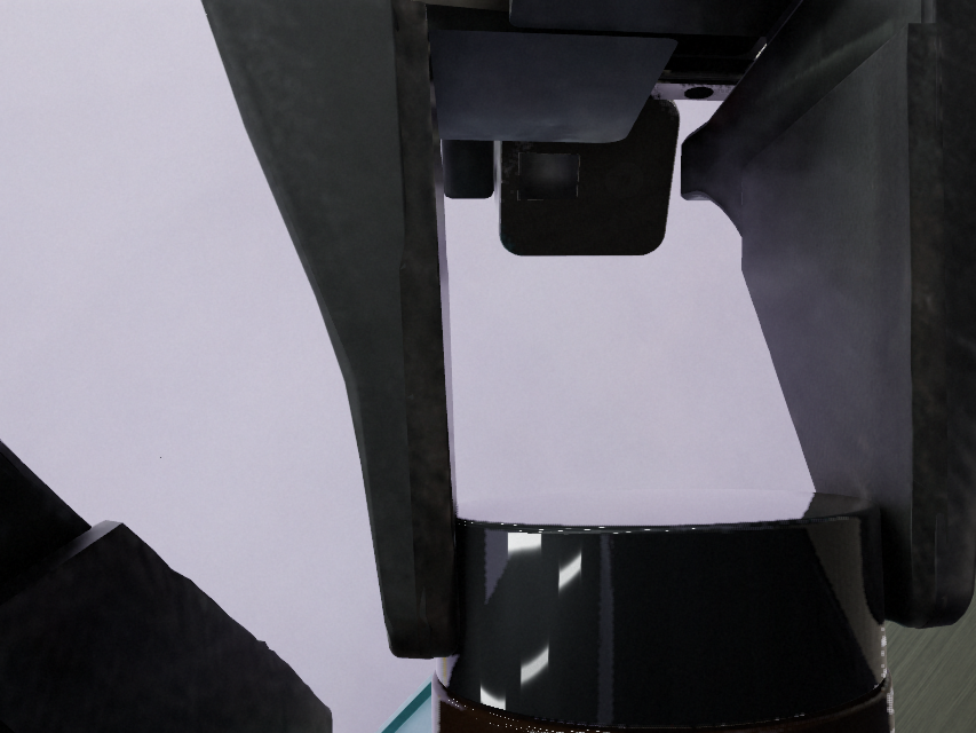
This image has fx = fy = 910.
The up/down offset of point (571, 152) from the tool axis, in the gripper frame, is 0.062 m up.
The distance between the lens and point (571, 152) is 0.213 m.
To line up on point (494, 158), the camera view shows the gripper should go up.
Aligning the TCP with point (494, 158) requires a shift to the left.
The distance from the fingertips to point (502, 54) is 0.097 m.
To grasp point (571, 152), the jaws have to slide left.
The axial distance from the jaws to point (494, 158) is 0.147 m.
